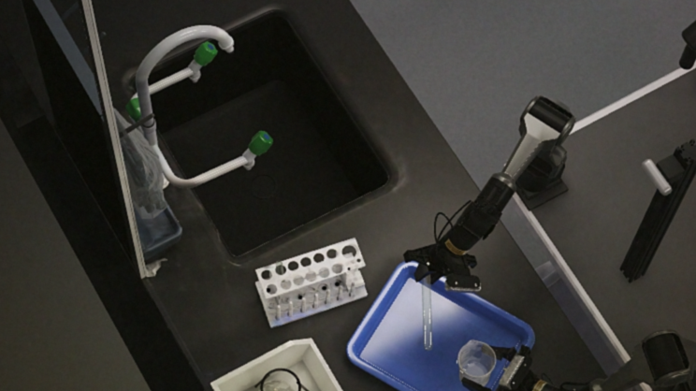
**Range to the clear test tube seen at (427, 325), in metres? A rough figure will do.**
Depth: 3.3 m.

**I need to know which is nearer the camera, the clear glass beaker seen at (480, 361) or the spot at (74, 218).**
The clear glass beaker seen at (480, 361), I think.

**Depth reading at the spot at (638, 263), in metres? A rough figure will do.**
About 3.5 m.

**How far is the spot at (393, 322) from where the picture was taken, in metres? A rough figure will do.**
Maybe 3.5 m.

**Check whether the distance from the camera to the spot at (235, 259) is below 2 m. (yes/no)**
no

